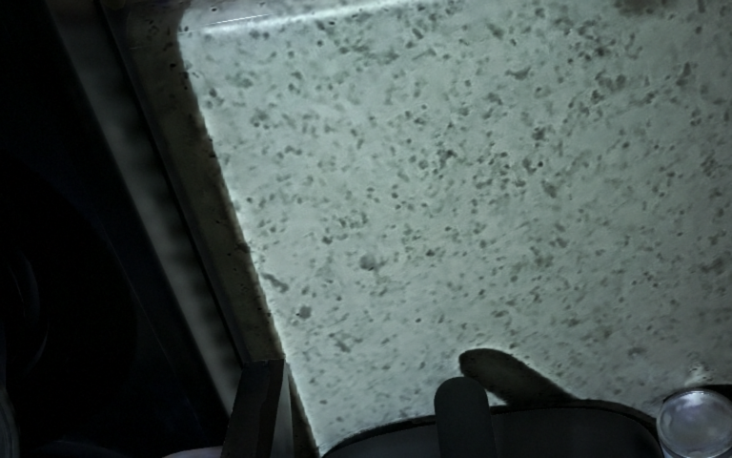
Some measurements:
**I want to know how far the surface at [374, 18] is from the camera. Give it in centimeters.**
38.8 cm

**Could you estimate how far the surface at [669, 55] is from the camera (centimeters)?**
40.6 cm

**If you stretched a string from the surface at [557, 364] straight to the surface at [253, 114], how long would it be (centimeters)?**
27.2 cm

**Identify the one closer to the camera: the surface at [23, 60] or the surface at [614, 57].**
the surface at [23, 60]

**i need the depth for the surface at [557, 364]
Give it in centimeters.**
56.5 cm

